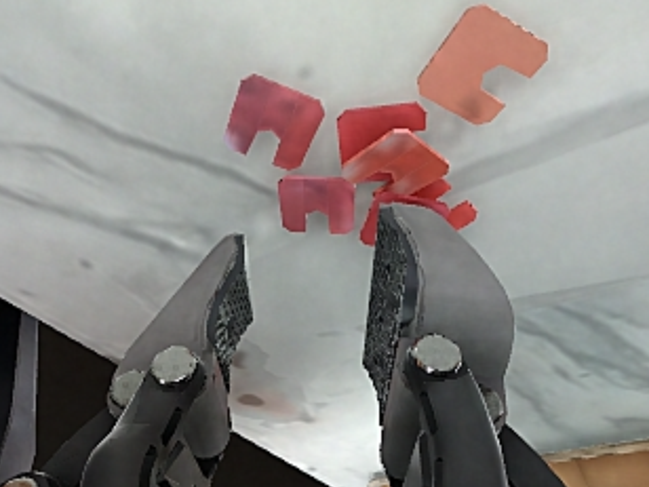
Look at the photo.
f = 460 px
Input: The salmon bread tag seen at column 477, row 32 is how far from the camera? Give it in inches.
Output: 4.2 inches.
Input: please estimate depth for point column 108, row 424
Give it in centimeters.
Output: 8.4 centimeters.
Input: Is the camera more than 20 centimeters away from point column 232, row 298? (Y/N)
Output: N.
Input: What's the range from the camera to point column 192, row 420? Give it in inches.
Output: 3.4 inches.
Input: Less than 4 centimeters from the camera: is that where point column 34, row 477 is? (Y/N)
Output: N.
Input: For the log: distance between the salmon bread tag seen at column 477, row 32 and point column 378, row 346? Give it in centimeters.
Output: 7.7 centimeters.
